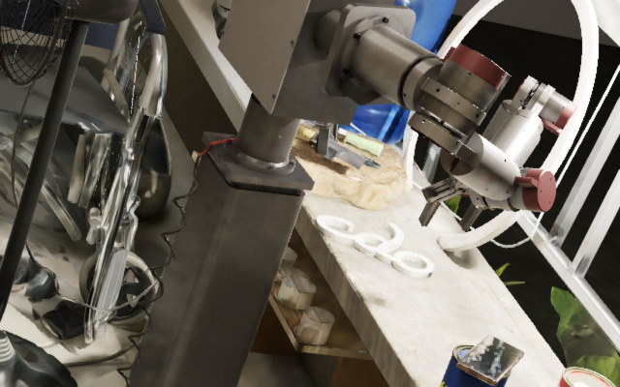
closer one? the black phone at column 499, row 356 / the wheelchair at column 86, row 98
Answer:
Closer: the black phone
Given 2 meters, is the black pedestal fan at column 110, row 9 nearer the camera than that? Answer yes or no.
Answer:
no
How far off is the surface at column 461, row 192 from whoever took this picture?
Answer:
I'd estimate 3.78 meters.
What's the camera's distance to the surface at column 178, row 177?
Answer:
5.55 meters, roughly.
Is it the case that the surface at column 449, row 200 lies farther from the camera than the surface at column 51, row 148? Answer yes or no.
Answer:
yes
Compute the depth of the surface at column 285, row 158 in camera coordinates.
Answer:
It's 3.63 meters away.
